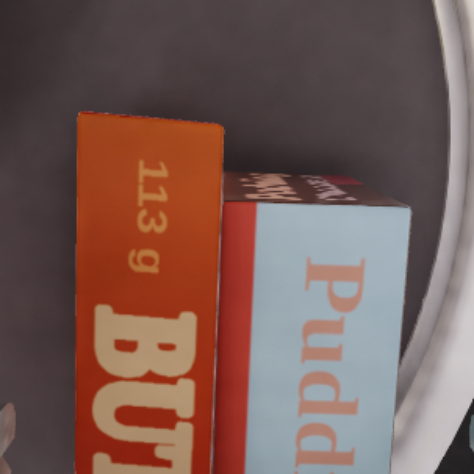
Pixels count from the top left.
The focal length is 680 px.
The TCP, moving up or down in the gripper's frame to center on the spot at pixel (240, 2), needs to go 0.078 meters up.
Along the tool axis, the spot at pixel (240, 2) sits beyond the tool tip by 0.055 meters.
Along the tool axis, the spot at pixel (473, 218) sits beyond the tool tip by 0.050 meters.
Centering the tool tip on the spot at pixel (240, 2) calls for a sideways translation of 0.001 meters right.
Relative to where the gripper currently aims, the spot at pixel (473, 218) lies 0.052 meters right and 0.031 meters up.
